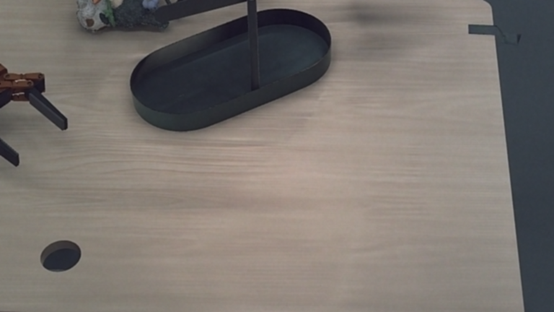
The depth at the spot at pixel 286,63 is 5.2 ft.
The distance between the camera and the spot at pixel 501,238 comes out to 4.5 ft.
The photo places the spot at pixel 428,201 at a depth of 4.6 ft.
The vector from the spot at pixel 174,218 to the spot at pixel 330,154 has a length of 0.7 ft.
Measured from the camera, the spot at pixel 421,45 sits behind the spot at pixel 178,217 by 0.7 ft.
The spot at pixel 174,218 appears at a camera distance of 4.6 ft.
